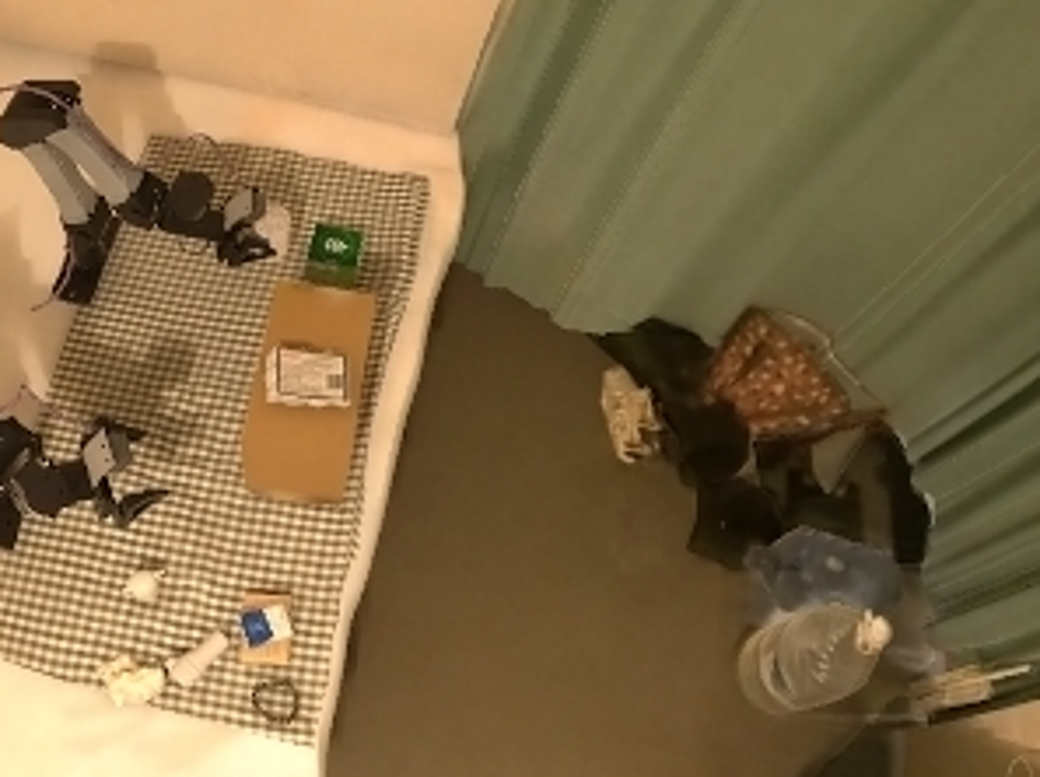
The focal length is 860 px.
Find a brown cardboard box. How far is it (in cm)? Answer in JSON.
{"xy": [313, 460], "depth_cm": 119.0}
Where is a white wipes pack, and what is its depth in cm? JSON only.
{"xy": [302, 365], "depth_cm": 115.8}
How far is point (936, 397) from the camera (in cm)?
250.2
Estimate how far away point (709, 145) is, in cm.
174.4
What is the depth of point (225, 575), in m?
1.237
